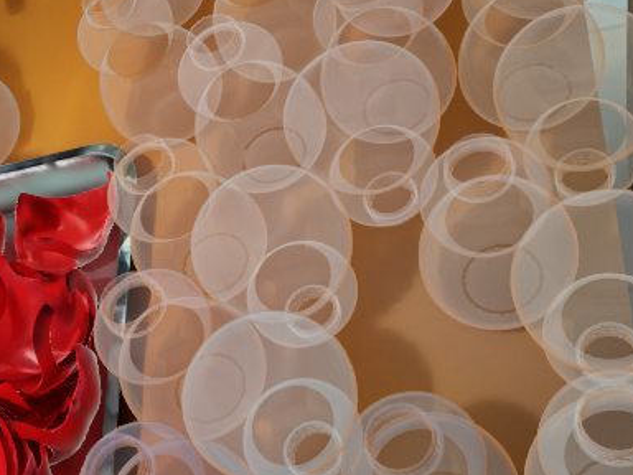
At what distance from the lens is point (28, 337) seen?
70.6 cm

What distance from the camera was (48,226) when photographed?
784 millimetres

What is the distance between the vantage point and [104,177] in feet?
2.619

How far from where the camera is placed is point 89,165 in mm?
789

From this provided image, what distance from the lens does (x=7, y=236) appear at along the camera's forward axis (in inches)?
31.72

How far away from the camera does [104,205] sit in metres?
0.773

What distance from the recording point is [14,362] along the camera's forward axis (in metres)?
0.686

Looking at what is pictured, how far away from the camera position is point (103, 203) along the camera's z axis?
0.775 m

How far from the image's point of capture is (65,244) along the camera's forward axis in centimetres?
69.4
